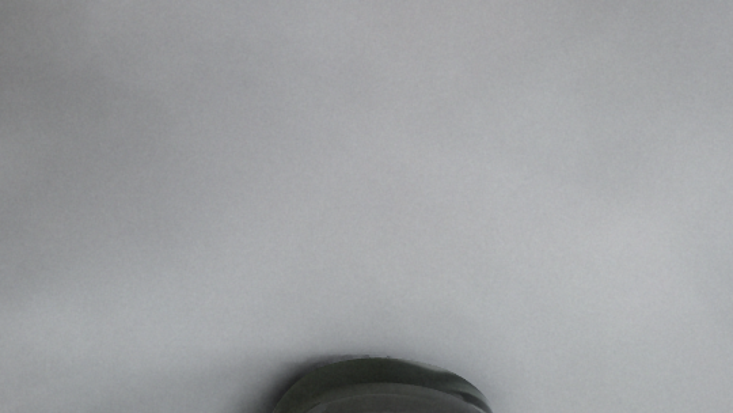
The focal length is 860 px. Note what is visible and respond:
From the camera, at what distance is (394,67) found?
24.9 cm

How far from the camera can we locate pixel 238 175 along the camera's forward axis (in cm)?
26.5

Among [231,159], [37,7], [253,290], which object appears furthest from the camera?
[253,290]

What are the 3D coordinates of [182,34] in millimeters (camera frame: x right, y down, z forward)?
(-52, -49, 243)

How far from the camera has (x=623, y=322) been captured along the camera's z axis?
295 mm

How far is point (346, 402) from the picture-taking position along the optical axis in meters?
0.292

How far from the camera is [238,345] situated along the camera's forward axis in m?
0.297

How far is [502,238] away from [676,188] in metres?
0.056

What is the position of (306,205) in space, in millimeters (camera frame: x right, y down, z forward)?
(-19, 0, 270)

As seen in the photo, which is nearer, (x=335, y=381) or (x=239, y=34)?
(x=239, y=34)

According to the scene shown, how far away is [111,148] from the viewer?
0.259 m

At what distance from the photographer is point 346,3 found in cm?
23.9

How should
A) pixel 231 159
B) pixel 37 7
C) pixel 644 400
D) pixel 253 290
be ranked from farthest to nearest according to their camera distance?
pixel 644 400 → pixel 253 290 → pixel 231 159 → pixel 37 7

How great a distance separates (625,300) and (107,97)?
18.0 centimetres

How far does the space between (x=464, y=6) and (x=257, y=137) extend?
0.238 ft

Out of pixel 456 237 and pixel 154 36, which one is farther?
pixel 456 237

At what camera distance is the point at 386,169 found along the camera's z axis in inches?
10.42

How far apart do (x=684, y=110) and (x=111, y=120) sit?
17.1cm

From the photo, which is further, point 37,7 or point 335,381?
point 335,381

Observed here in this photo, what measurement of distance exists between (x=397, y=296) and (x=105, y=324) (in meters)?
0.100

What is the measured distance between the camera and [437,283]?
286 mm

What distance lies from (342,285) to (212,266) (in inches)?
1.71

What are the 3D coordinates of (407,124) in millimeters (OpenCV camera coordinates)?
(12, -25, 258)
